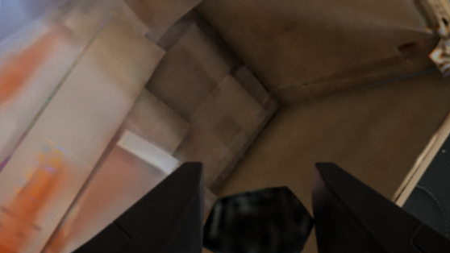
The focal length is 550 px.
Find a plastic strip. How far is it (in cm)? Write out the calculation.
Location: (2, 251)
Opposite edges: (27, 135), (89, 174)
Span in the image = sqrt((89 - 27)^2 + (174 - 135)^2) = 73 px
Actual span: about 4.6 cm
Distance = focal length * actual span / span in the image = 550 * 4.6 / 73 = 34.7 cm
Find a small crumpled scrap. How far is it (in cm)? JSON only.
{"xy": [231, 234], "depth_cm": 12.1}
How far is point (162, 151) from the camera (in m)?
0.386
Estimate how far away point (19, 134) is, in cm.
35.2
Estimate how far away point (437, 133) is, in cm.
25.2
